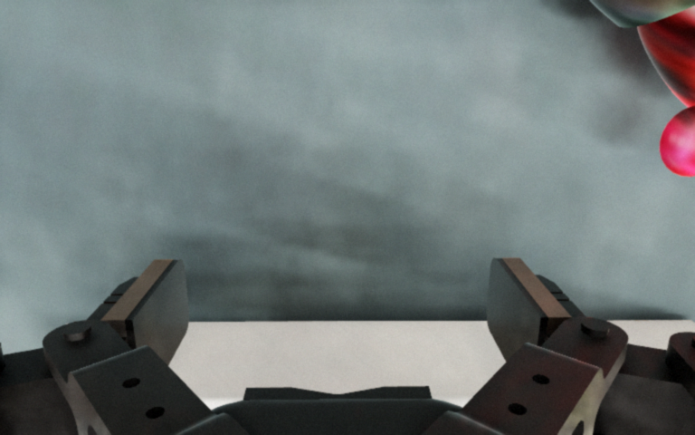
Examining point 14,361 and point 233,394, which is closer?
point 14,361

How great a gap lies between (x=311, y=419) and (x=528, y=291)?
0.065m

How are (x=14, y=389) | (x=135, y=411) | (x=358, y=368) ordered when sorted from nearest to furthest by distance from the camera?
(x=135, y=411)
(x=14, y=389)
(x=358, y=368)

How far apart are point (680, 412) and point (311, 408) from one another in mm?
69

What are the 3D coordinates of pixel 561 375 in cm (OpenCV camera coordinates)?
(3.3, 2.4, 8.0)

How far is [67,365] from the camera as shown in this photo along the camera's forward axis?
92 millimetres

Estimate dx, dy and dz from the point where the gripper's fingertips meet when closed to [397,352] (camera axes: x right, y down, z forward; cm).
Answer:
(1.7, 2.1, 0.0)

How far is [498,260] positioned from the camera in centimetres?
14.0

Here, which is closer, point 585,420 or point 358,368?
point 585,420

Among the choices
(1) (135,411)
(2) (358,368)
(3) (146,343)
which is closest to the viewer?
(1) (135,411)

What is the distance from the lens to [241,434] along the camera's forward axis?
64 millimetres

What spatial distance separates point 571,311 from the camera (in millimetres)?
122

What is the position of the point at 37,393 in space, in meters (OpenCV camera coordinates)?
(-0.057, 0.032, 0.097)

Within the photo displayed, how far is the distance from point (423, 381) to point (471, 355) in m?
0.020

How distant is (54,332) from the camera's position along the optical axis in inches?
4.03

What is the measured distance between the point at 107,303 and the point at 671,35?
14.5cm

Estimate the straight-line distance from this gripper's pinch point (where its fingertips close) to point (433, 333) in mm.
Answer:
36

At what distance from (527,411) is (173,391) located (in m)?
0.050

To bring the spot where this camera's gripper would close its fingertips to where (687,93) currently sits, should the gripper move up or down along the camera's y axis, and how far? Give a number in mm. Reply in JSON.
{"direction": "up", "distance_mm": 48}

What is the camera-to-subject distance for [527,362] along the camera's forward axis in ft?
0.275

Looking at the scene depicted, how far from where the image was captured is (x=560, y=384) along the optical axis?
78 mm

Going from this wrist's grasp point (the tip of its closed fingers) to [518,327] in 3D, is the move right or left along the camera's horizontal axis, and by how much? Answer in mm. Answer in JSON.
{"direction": "right", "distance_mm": 43}

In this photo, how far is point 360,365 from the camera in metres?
0.148

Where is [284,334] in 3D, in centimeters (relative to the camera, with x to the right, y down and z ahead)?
(-2.0, 3.6, 16.3)

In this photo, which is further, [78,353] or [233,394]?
[233,394]

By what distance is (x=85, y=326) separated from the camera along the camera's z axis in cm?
10.1
